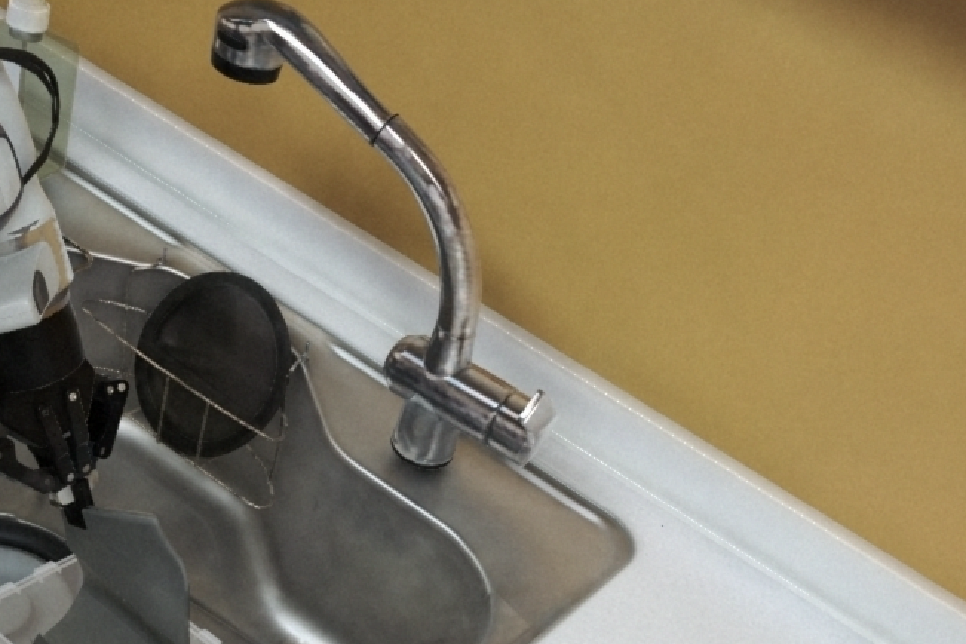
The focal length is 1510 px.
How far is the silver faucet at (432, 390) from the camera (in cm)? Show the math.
Actual size ≈ 8.9 cm
Endpoints: (396, 342), (466, 434)
Apparent size = sqrt((466 - 396)^2 + (434 - 342)^2) = 116 px
Distance = focal length * actual size / apparent size = 1510 * 8.9 / 116 = 115.9 cm
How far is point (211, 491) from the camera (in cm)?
137.7
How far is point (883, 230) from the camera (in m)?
1.033
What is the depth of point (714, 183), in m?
1.096
